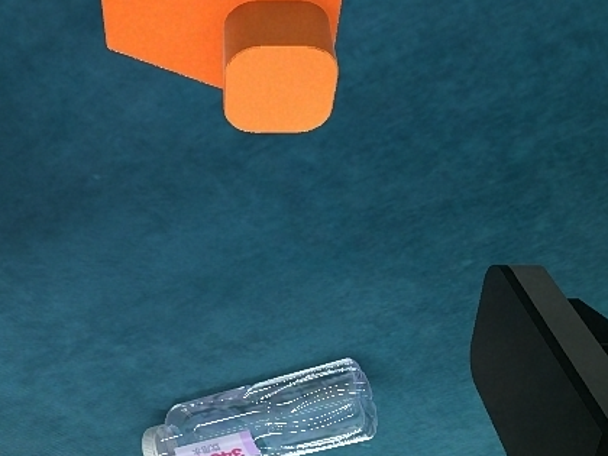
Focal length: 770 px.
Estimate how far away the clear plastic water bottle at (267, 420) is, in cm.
59.5
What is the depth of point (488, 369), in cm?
11.6
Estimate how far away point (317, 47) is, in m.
0.181
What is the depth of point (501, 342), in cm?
11.1
